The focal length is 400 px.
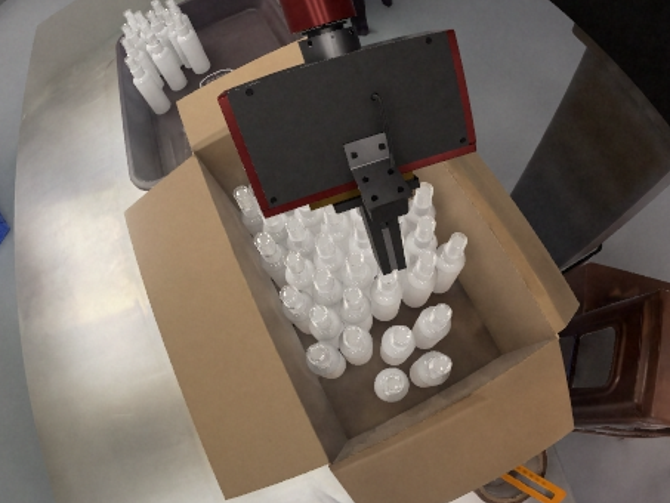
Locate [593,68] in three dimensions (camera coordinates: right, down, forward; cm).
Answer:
(26.2, -18.1, 31.6)

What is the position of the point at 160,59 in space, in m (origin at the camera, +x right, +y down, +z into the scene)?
(-0.335, -0.378, 0.673)

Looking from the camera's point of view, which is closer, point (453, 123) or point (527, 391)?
point (453, 123)

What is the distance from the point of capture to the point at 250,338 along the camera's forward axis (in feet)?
1.204

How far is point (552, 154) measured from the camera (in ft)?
1.486

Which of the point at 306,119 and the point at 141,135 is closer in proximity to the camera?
the point at 306,119

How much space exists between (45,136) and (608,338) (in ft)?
6.314

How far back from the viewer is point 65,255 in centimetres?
65.6

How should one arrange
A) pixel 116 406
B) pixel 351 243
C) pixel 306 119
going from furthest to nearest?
1. pixel 116 406
2. pixel 351 243
3. pixel 306 119

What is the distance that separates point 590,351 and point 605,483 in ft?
1.675

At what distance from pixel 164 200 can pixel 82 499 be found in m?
0.532

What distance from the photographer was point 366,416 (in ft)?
1.672

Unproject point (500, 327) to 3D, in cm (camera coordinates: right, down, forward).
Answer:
(21.5, 9.7, 48.3)

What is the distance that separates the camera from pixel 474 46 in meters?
1.808

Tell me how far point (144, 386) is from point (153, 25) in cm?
69.6

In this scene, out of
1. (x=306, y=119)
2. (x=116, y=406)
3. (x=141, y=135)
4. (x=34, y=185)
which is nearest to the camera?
(x=306, y=119)

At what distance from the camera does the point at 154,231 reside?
432 millimetres

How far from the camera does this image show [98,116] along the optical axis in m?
0.779

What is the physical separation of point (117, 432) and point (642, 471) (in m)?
1.713

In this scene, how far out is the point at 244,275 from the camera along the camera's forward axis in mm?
390

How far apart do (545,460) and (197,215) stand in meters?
0.505

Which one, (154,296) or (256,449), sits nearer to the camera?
(256,449)

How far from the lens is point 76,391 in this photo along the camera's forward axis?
56.0cm
